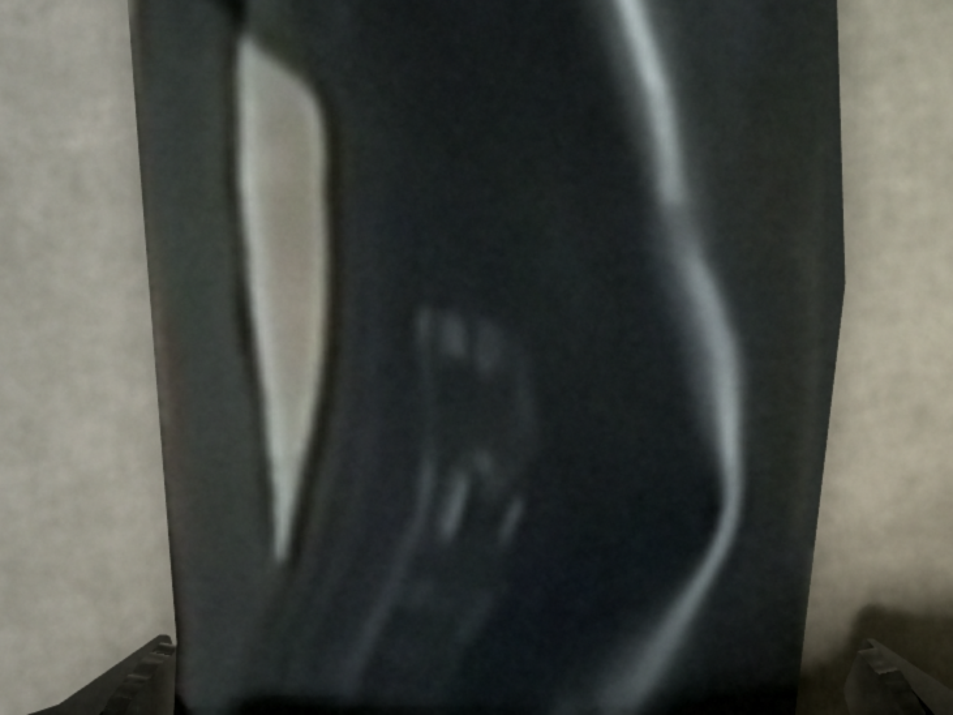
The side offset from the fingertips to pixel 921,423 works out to 0.07 meters to the right.
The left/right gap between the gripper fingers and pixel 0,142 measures 0.08 meters to the left.
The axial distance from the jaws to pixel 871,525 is 0.01 meters.
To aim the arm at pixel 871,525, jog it 0.06 meters to the right and 0.01 meters up.
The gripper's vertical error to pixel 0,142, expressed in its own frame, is 0.07 meters up.
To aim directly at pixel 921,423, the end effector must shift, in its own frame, up.
